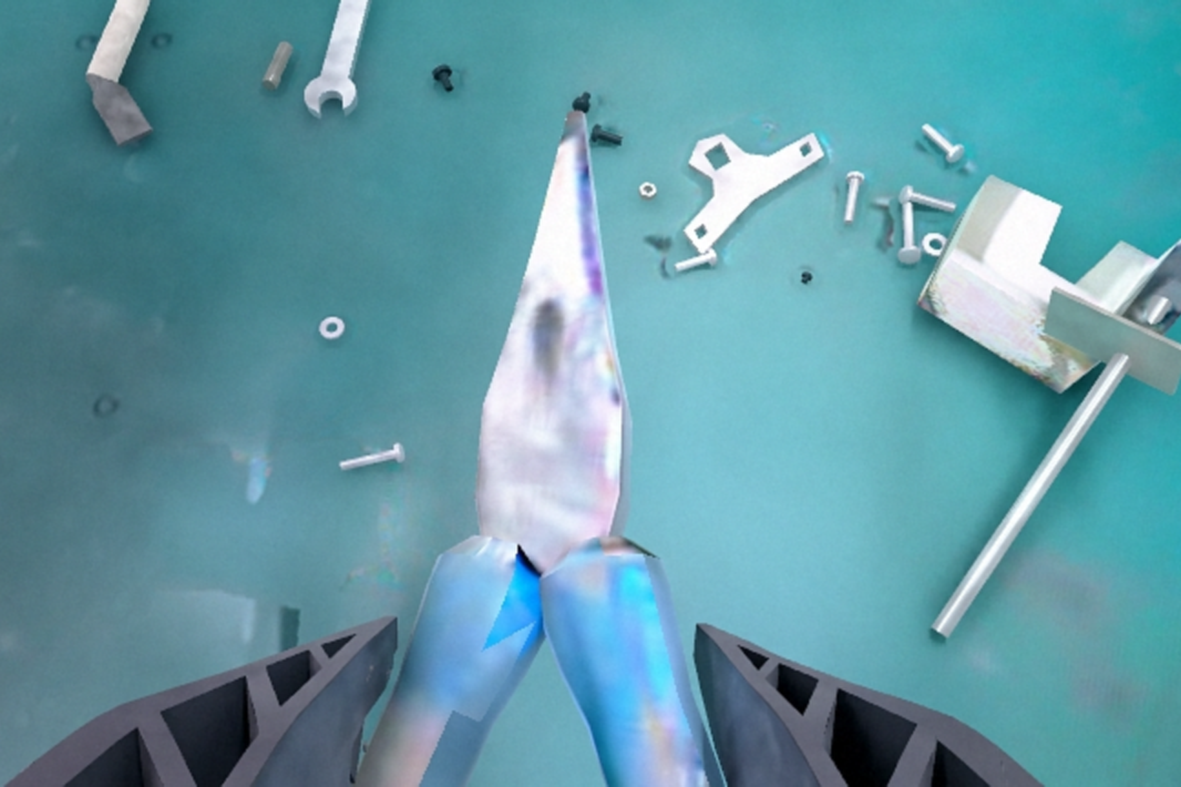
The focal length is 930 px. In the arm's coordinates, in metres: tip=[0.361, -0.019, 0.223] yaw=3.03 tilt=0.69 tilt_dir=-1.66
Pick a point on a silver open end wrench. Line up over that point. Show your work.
Silver open end wrench: at (350, 15)
Spot straight below the gripper: (554, 739)
Offset right in the picture: about -0.079 m
Offset up in the picture: about 0.239 m
Picture right, in the arm's axes = (cos(yaw), sin(yaw)) = (cos(3.03), sin(3.03)) = (-0.994, 0.111)
Picture up, in the arm's axes = (-sin(yaw), cos(yaw)) = (-0.111, -0.994)
Move = offset right * picture right + offset up * picture up = -0.079 * (-0.994, 0.111) + 0.239 * (-0.111, -0.994) = (0.052, -0.246) m
Goal = tip + move = (0.361, -0.019) + (0.052, -0.246) = (0.413, -0.265) m
Length of the move = sqrt(0.052^2 + (-0.246)^2) = 0.251 m
Lined up to begin with (within 0.02 m)? 0.251 >= 0.02, so no
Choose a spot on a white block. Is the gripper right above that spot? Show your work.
White block: at (1008, 239)
Spot straight below the gripper: (554, 739)
Offset right in the picture: about 0.124 m
Offset up in the picture: about 0.133 m
Picture right, in the arm's axes = (cos(yaw), sin(yaw)) = (cos(3.03), sin(3.03)) = (-0.994, 0.111)
Picture up, in the arm's axes = (-sin(yaw), cos(yaw)) = (-0.111, -0.994)
Move = offset right * picture right + offset up * picture up = 0.124 * (-0.994, 0.111) + 0.133 * (-0.111, -0.994) = (-0.138, -0.118) m
Goal = tip + move = (0.361, -0.019) + (-0.138, -0.118) = (0.223, -0.137) m
Length of the move = sqrt((-0.138)^2 + (-0.118)^2) = 0.182 m
Lined up (within 0.02 m)? 0.182 >= 0.02, so no
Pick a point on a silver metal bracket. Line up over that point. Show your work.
Silver metal bracket: at (729, 183)
Spot straight below the gripper: (554, 739)
Offset right in the picture: about 0.051 m
Offset up in the picture: about 0.171 m
Picture right, in the arm's axes = (cos(yaw), sin(yaw)) = (cos(3.03), sin(3.03)) = (-0.994, 0.111)
Picture up, in the arm's axes = (-sin(yaw), cos(yaw)) = (-0.111, -0.994)
Move = offset right * picture right + offset up * picture up = 0.051 * (-0.994, 0.111) + 0.171 * (-0.111, -0.994) = (-0.070, -0.164) m
Goal = tip + move = (0.361, -0.019) + (-0.070, -0.164) = (0.291, -0.183) m
Length of the move = sqrt((-0.070)^2 + (-0.164)^2) = 0.178 m
Lined up to begin with (within 0.02 m)? 0.178 >= 0.02, so no
